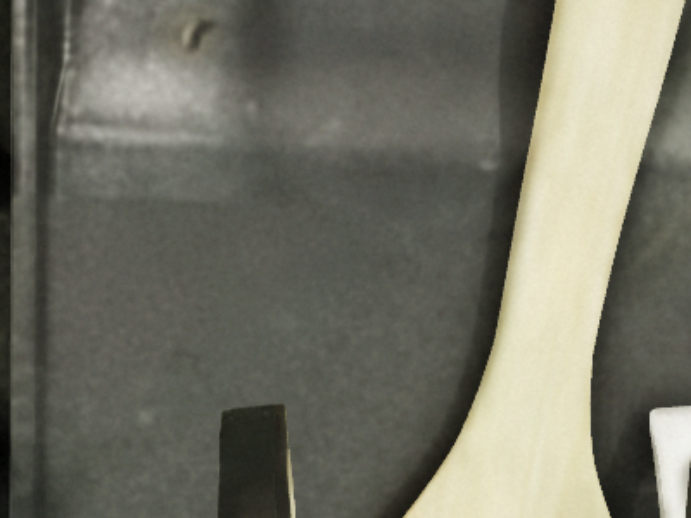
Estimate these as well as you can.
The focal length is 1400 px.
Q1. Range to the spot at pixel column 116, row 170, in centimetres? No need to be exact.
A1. About 27 centimetres from the camera.

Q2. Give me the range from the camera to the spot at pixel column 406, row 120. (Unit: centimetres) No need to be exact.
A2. It's roughly 27 centimetres from the lens.

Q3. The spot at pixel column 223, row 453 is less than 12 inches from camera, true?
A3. yes

